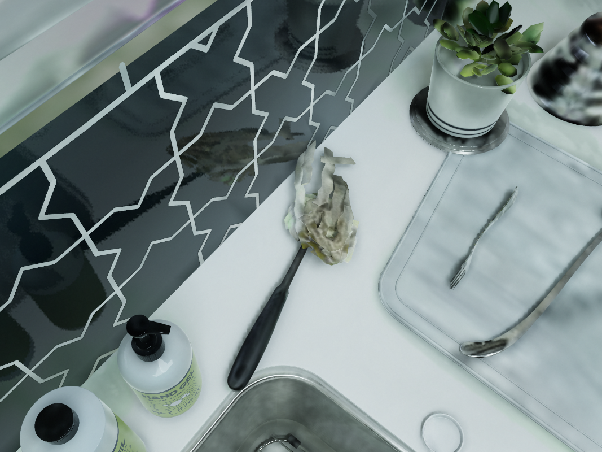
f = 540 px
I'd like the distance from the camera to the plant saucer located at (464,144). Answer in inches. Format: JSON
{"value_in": 30.3}
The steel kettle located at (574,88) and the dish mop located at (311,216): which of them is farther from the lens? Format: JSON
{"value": "steel kettle"}
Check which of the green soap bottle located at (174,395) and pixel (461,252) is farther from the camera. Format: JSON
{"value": "pixel (461,252)"}
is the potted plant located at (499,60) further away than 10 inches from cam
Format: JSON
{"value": true}
